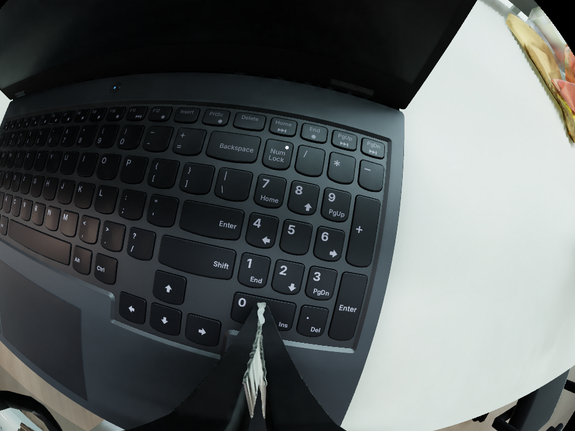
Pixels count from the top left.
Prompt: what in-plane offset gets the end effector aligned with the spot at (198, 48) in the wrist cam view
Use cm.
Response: 3.5 to the left and 12.0 up

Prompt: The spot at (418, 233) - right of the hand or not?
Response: Yep

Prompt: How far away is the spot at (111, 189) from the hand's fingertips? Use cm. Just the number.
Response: 10.3

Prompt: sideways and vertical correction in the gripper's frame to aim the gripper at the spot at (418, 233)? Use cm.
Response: 9.4 to the right and 2.0 up

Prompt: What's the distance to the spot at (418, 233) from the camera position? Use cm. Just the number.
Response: 13.0

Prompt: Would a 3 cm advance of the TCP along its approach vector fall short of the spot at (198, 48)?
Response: Yep

